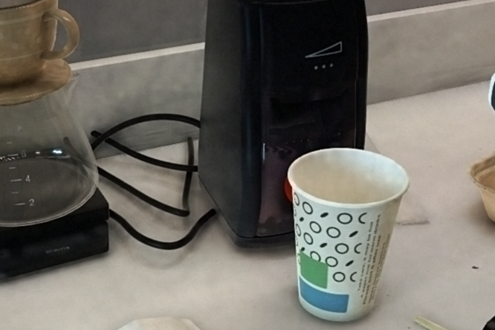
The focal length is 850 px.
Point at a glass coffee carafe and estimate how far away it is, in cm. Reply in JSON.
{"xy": [45, 170], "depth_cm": 71.1}
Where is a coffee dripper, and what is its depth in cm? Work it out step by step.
Pixel: (6, 44)
Edges: (3, 9), (11, 103)
Apparent size = √((11 - 3)² + (103 - 9)²) = 94 px
Real size ≈ 7.3 cm
Distance = focal length · real size / apparent size = 850 · 7.3 / 94 = 66.0 cm
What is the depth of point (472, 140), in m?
0.936
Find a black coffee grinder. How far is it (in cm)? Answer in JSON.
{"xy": [272, 3], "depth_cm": 65.8}
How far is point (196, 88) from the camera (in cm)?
90.6
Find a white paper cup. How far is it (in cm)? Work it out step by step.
Pixel: (371, 189)
Edges: (348, 148), (348, 321)
Apparent size = 321 - 148 = 173 px
Real size ≈ 13.5 cm
Distance = focal length · real size / apparent size = 850 · 13.5 / 173 = 66.3 cm
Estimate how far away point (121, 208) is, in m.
0.816
